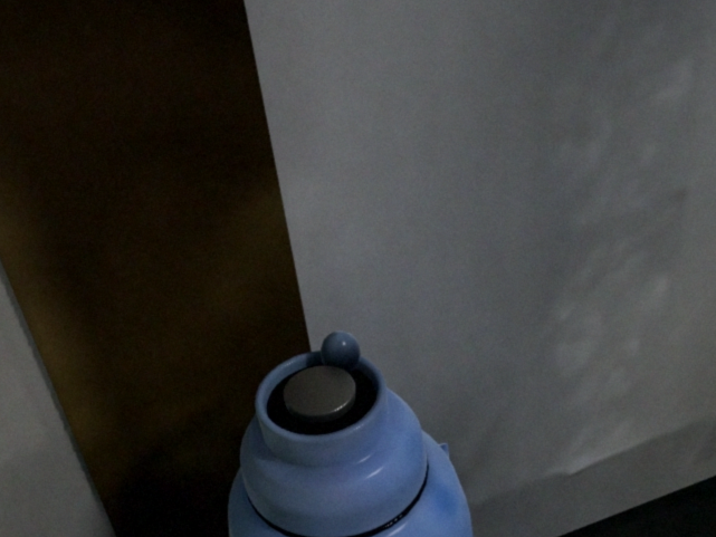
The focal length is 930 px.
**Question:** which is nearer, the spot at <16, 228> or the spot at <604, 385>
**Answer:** The spot at <16, 228>

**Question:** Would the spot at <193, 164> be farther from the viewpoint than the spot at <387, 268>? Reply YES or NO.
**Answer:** NO

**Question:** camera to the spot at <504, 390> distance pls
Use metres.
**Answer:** 0.756 meters

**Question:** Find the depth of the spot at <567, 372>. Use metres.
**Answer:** 0.773 meters

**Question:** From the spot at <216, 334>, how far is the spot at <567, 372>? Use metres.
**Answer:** 0.312 meters

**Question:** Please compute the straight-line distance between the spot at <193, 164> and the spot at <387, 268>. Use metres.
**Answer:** 0.166 meters

